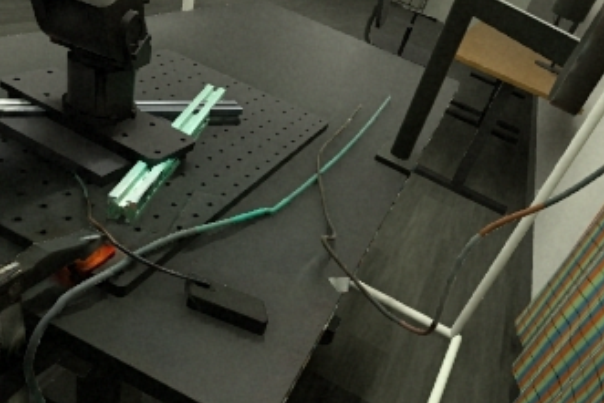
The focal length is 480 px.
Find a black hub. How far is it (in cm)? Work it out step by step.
Location: (199, 294)
Edge pixels: (184, 287), (268, 320)
Span in the image = sqrt((268 - 184)**2 + (320 - 287)**2) = 90 px
Real span ~ 7.4 cm
Depth = focal length * real span / span in the image = 480 * 7.4 / 90 = 39.5 cm
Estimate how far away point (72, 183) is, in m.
0.45
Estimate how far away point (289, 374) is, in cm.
37.0
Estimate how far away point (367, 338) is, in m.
1.66
